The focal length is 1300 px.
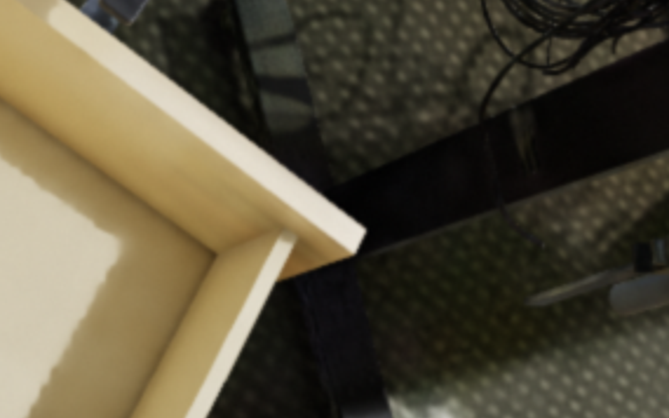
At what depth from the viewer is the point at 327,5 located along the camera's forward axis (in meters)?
1.662

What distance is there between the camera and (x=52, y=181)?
82.4 cm

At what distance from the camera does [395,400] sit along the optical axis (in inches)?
62.48

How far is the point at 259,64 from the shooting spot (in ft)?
4.935

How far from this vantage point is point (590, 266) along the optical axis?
1797mm

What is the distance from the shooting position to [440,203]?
4.170 feet

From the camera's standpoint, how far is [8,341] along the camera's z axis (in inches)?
30.90

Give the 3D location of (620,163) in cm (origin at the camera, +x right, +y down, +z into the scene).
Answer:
(22.8, -3.6, 107.6)

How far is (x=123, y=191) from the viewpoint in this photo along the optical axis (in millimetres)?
850

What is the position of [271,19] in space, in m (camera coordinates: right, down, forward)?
(-0.075, -0.220, 1.528)

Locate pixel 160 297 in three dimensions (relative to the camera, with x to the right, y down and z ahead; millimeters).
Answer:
(-114, 58, 847)

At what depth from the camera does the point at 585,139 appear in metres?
1.103
